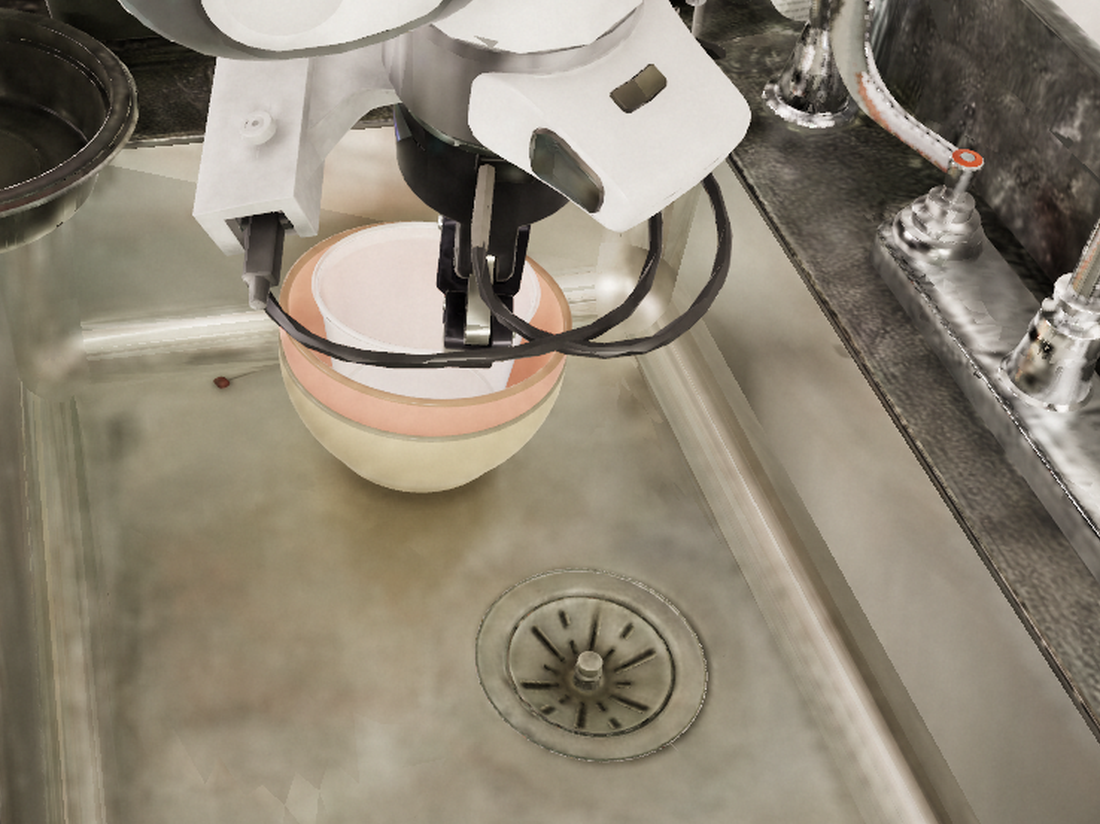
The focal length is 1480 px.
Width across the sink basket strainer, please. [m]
0.083
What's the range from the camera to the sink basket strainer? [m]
0.759
